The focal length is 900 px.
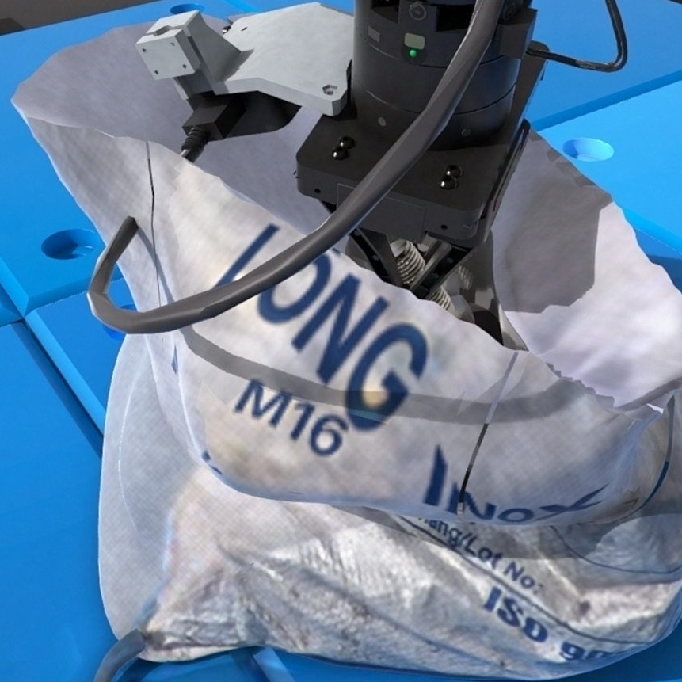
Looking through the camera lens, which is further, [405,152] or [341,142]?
[341,142]

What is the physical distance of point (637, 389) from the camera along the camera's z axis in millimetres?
278

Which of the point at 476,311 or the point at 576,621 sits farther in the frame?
the point at 476,311

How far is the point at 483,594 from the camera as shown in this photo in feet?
1.11

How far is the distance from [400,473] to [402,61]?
0.13 metres

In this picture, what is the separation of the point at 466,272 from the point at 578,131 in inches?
13.24

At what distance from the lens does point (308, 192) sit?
308 mm

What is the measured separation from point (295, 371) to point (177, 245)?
60mm

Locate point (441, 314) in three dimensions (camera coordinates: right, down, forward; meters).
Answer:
(0.029, -0.008, 0.258)

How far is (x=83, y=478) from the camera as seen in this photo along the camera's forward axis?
1.504ft

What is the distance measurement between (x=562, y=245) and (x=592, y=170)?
15.01 inches

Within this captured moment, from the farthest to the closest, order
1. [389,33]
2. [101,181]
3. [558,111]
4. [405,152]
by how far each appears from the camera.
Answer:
[558,111], [101,181], [389,33], [405,152]

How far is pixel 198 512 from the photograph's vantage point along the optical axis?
14.22 inches

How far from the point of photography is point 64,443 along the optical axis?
18.82 inches

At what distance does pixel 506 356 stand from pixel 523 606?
123mm

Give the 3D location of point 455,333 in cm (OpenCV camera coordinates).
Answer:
(3.2, -0.2, 25.6)

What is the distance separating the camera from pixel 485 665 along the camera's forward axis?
35.3 centimetres

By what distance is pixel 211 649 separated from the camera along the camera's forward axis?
0.38 m

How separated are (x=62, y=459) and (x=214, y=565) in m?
0.14

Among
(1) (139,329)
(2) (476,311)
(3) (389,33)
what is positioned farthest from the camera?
(2) (476,311)

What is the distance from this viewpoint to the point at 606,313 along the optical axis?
324mm

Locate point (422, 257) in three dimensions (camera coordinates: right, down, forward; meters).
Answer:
(0.036, -0.037, 0.398)

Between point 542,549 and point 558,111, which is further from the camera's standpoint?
point 558,111
